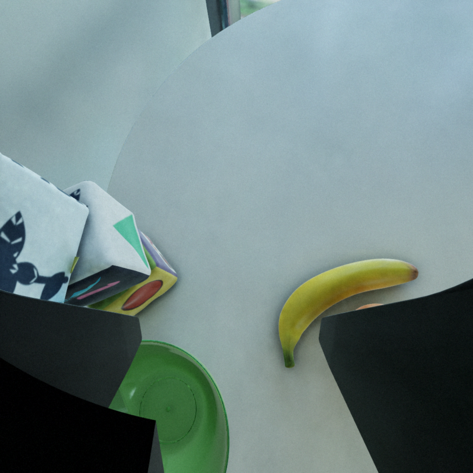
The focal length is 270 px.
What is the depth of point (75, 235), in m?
0.18
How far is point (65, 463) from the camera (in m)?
0.02
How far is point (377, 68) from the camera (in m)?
0.43
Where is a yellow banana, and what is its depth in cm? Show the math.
Location: (328, 283)
Endpoints: (279, 338), (390, 259)
Size in the image = √((390 - 279)² + (338 - 259)²) = 136 px
True size ≈ 15.2 cm
Distance = focal length × true size / size in the image = 270 × 15.2 / 136 = 30.2 cm
